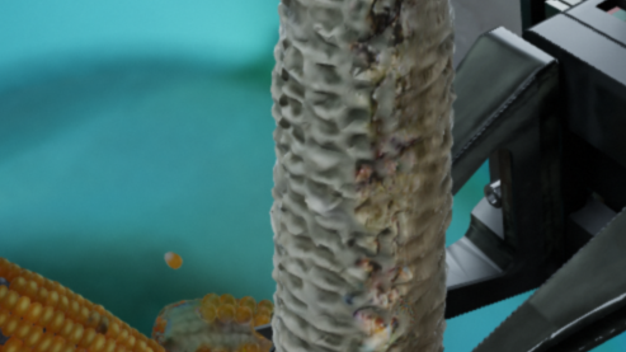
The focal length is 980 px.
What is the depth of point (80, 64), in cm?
28.1
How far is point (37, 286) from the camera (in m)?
0.35
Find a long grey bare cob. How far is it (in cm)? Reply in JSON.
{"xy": [353, 41], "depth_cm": 12.7}
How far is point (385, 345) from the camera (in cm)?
15.1
